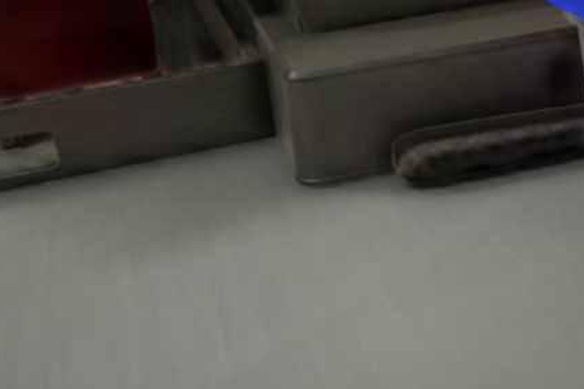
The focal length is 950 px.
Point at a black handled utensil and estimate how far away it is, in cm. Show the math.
Position in the image: (416, 147)
Edge pixels: (488, 117), (497, 168)
Apparent span = √((497 − 488)² + (168 − 117)²) = 52 px
Actual span ≈ 1.9 cm
Depth = focal length × actual span / apparent span = 950 × 1.9 / 52 = 34.7 cm
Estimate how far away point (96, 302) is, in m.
0.30
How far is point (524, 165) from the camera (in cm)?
35.5
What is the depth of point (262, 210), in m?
0.34
